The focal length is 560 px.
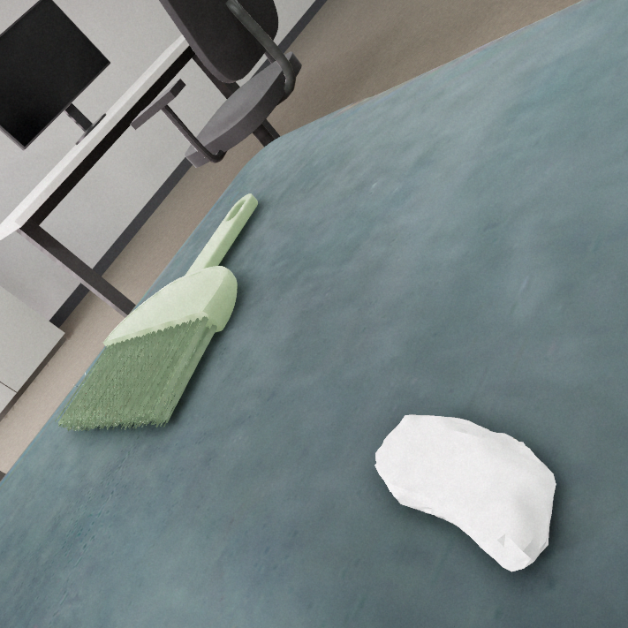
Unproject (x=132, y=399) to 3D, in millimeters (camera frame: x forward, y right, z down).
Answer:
(294, -96, 45)

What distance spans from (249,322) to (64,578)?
0.15 m

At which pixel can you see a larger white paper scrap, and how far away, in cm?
(516, 525), 11.6 cm

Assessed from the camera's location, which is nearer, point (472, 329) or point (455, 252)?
point (472, 329)

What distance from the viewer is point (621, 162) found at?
19.1cm

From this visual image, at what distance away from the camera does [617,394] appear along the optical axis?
0.447ft

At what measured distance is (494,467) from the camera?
0.13m

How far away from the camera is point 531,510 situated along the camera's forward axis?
12.0cm

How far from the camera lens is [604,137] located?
206 millimetres

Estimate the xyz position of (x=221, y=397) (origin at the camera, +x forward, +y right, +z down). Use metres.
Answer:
(0.262, -0.044, 0.040)

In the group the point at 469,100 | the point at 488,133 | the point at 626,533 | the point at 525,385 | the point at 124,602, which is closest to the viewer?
the point at 626,533

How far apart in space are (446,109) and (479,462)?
0.771ft

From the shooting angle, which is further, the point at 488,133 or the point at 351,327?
the point at 488,133

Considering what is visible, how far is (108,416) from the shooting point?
0.30 metres

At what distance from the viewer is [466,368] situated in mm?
174

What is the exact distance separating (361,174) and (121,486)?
0.694 ft

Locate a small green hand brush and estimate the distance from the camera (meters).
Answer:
(160, 324), 0.331 meters

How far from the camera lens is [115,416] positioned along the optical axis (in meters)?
0.30

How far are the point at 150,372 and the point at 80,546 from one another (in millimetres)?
92
